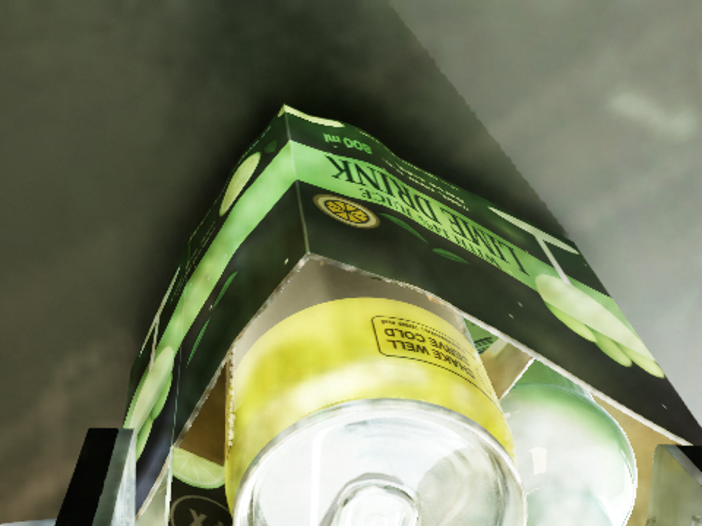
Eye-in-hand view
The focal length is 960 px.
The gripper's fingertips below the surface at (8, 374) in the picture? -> Yes
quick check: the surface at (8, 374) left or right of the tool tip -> Left
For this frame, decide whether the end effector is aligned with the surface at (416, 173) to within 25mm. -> No
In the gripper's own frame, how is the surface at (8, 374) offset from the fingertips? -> Left: 105mm, down: 44mm, forward: 161mm
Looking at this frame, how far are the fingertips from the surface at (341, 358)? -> Roughly 19mm
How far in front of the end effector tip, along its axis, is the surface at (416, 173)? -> Roughly 126mm
